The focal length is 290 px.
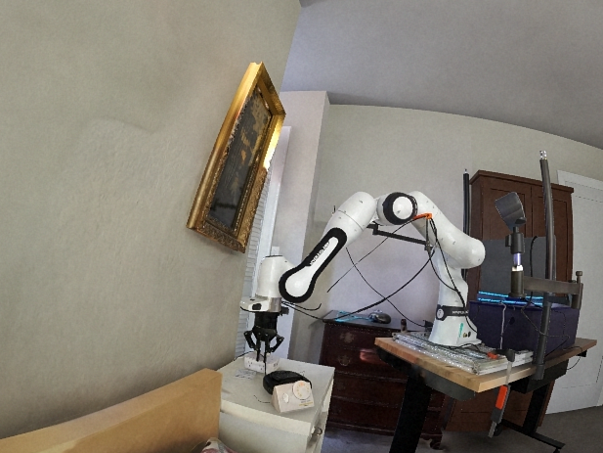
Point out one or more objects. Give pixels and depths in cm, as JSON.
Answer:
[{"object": "dresser drawer", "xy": [341, 339], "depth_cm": 155.3}]

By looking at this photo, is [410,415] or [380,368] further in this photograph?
[380,368]

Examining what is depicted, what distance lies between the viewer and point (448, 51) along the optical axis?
142.8cm

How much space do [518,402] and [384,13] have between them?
272.7 centimetres

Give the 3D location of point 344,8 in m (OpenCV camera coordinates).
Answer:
(0.239, -1.252, 1.297)

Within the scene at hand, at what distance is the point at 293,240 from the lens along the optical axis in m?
2.017

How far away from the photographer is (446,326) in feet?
2.887

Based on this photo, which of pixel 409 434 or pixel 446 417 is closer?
pixel 409 434

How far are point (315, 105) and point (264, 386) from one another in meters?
2.058

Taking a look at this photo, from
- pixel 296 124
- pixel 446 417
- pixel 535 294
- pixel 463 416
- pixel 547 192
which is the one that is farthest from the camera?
pixel 296 124

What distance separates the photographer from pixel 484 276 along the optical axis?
43.92 inches

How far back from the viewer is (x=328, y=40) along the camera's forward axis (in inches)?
62.82

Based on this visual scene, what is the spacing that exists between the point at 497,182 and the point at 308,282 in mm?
1715

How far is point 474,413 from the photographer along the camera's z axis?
4.697 feet

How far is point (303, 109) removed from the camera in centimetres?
219.8

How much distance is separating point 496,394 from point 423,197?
0.702 m

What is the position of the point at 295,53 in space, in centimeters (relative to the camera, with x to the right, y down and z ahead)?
(-4.6, -122.3, 176.9)

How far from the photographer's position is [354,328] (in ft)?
5.082
